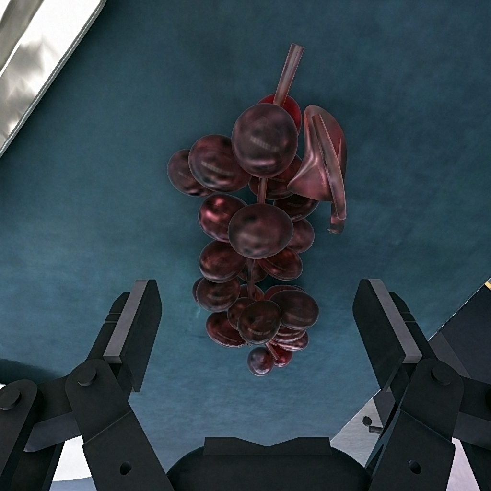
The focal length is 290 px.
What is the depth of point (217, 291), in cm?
12.3
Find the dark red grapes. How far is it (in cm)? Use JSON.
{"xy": [213, 169], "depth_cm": 8.4}
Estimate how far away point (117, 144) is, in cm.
12.3
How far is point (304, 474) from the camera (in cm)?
6.7
